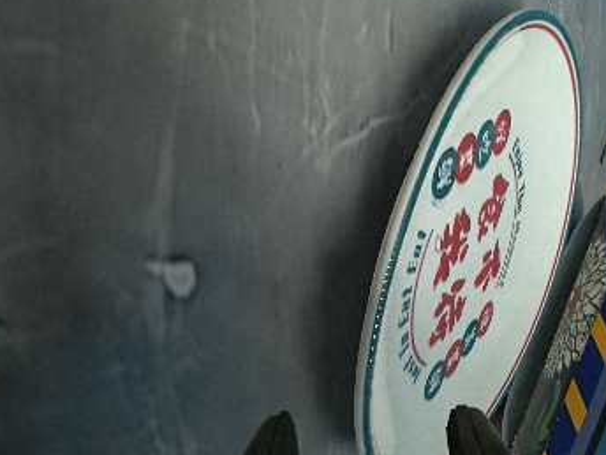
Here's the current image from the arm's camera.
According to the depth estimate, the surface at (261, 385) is six inches from the camera.
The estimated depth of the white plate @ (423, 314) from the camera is eight inches.
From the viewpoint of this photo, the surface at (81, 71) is three inches away.
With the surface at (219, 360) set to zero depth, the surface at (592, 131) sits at ten inches.
